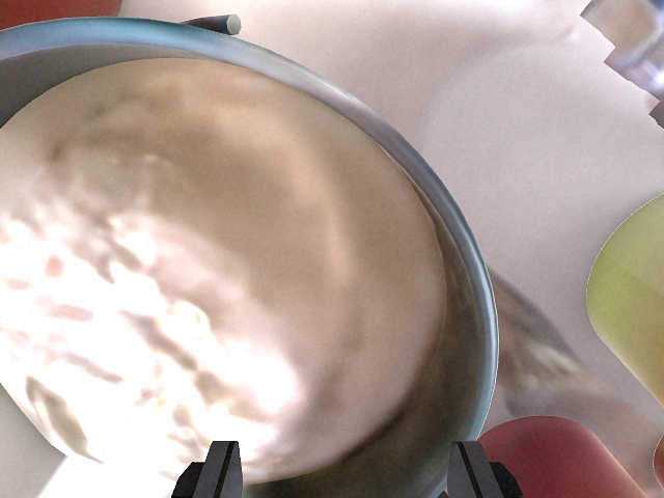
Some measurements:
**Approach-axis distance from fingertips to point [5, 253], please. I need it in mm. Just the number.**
117

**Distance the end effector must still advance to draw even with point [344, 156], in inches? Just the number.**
4.8

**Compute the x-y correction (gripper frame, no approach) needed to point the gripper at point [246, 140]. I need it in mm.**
46 left, 77 up

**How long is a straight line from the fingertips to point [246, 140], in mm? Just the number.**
151

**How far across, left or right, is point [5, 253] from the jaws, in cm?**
17.9 left

